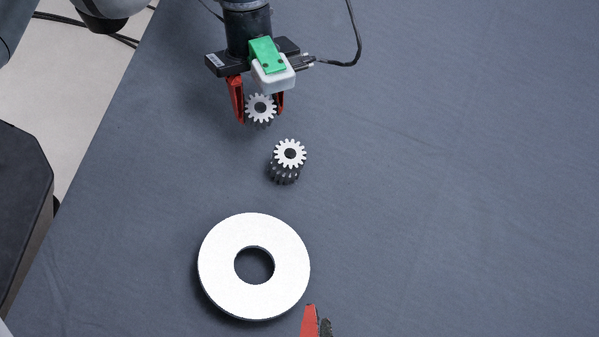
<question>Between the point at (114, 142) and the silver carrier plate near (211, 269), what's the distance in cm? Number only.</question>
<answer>22</answer>
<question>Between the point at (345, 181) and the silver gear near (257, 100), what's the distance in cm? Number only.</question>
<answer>16</answer>
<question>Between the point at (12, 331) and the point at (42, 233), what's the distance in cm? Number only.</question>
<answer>82</answer>
